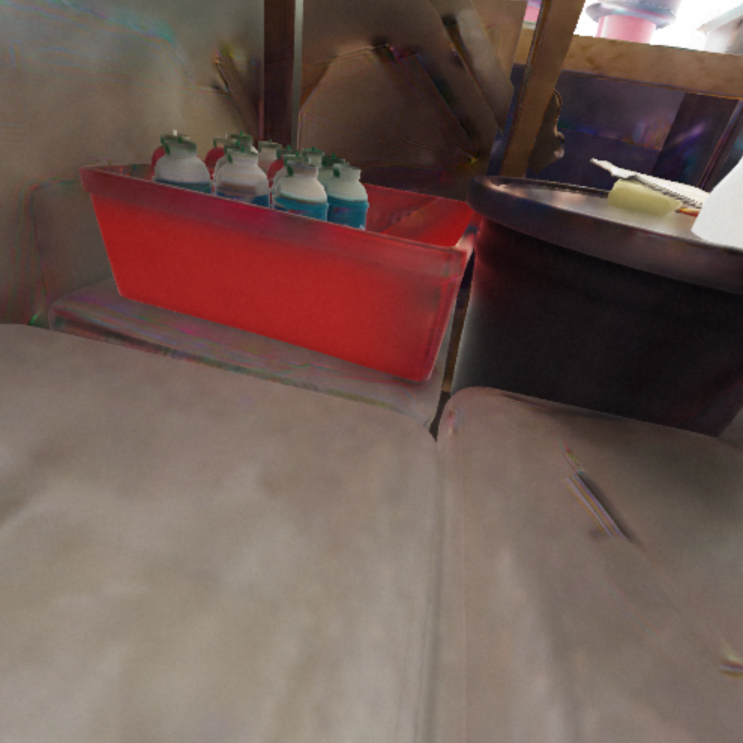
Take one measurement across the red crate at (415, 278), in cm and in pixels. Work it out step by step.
Real size ≈ 43.2 cm
Edge pixels: (82, 188), (456, 296)
Apparent size = √((456 - 82)² + (296 - 188)²) = 389 px
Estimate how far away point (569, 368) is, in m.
0.481
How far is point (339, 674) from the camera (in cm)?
19.8
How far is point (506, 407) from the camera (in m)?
0.419
